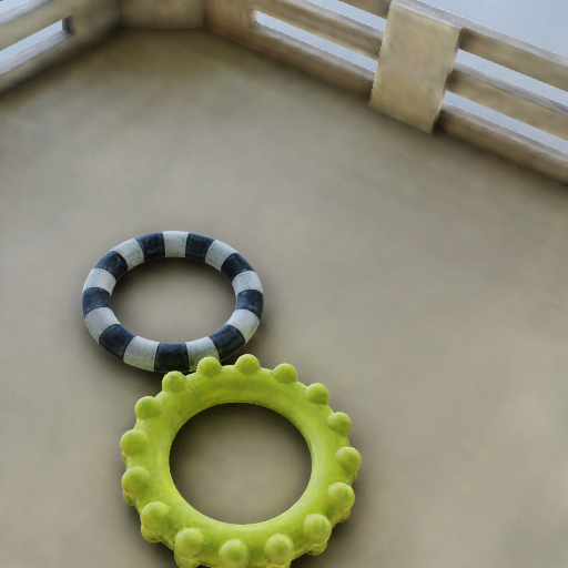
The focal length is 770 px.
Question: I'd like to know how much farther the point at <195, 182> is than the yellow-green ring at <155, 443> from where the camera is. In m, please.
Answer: 0.093

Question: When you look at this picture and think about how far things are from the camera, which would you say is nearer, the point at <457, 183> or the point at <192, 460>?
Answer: point at <192, 460>

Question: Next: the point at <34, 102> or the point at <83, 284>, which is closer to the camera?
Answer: point at <83, 284>

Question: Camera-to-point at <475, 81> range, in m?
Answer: 0.325

